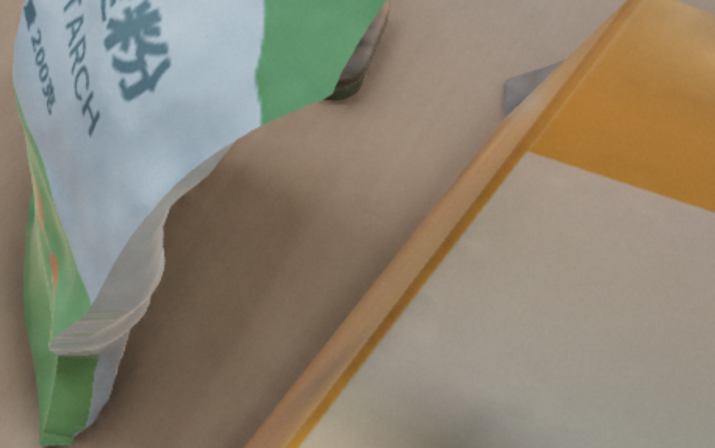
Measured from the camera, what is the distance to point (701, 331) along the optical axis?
0.339m

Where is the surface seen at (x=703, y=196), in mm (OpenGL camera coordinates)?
(87, 7, -366)

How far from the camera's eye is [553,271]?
13.50 inches

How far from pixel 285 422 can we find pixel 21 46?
11.1 centimetres

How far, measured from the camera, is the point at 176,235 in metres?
0.418

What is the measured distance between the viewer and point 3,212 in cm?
41.4

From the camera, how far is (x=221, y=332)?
1.309 ft

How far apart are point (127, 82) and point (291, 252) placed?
0.137m

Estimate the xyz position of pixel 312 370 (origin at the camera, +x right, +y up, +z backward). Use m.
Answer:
(-0.012, -0.039, -0.376)

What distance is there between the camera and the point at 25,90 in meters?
0.332

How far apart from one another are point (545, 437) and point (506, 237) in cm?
5.5

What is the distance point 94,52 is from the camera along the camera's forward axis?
0.989 feet

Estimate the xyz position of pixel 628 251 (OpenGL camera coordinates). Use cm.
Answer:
(6.5, -0.7, -35.1)

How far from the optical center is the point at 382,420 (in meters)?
0.309

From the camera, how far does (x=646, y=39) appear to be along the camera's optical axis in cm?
40.1

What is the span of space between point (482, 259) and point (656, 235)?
0.046 meters
